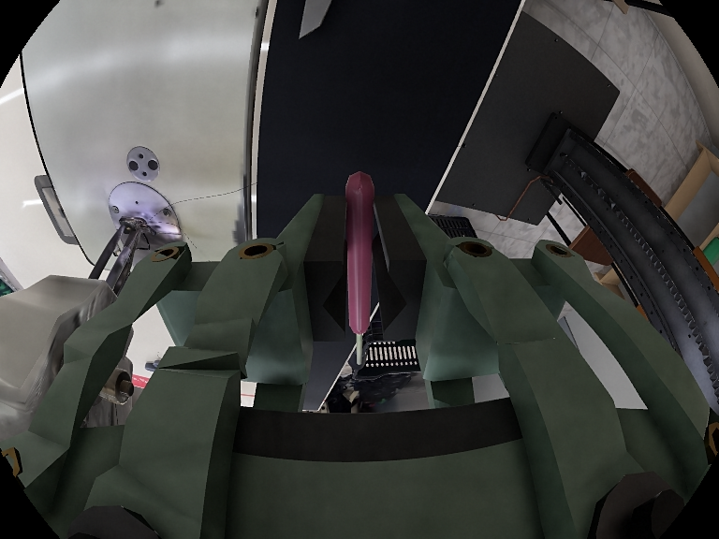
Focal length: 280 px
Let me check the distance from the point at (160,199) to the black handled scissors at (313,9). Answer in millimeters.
146 millimeters
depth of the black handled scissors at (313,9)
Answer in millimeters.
79 millimeters
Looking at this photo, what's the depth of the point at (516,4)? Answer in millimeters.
74 millimeters
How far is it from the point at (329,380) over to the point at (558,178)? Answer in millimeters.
678 millimeters
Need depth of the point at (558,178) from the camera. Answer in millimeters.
531 millimeters
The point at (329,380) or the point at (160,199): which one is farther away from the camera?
the point at (329,380)
